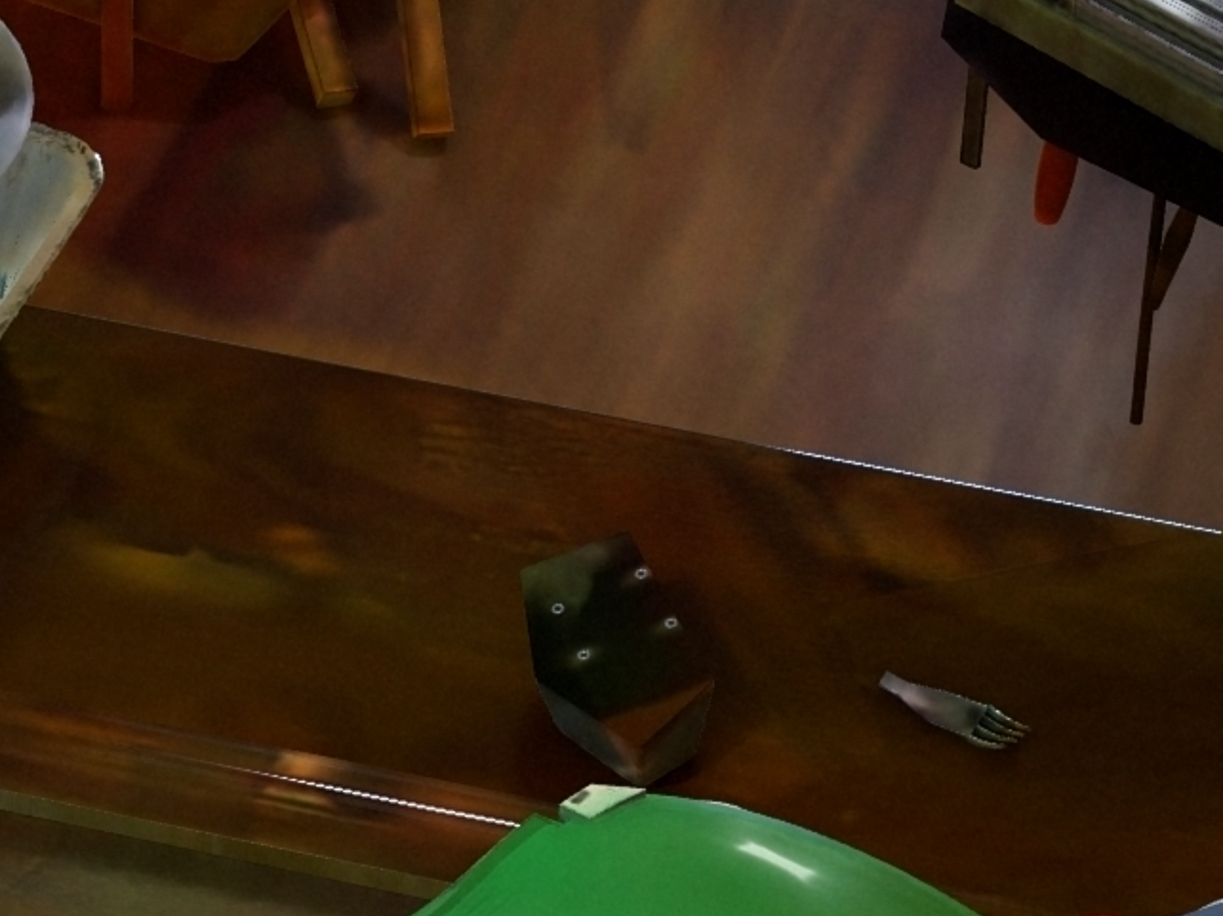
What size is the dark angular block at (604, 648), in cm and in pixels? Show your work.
Physical size: about 9.9 cm
Edge pixels: (552, 558), (673, 769)
Size in the image = sqrt((673 - 552)^2 + (769 - 558)^2) = 243 px
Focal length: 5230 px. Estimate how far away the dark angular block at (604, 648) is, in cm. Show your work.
Distance = focal length * physical size / size in the image = 5230 * 9.9 / 243 = 213.1 cm
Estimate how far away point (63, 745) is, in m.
2.038
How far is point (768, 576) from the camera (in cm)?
213.1
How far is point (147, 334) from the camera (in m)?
2.249
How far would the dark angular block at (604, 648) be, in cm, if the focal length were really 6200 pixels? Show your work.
Distance = focal length * physical size / size in the image = 6200 * 9.9 / 243 = 252.6 cm
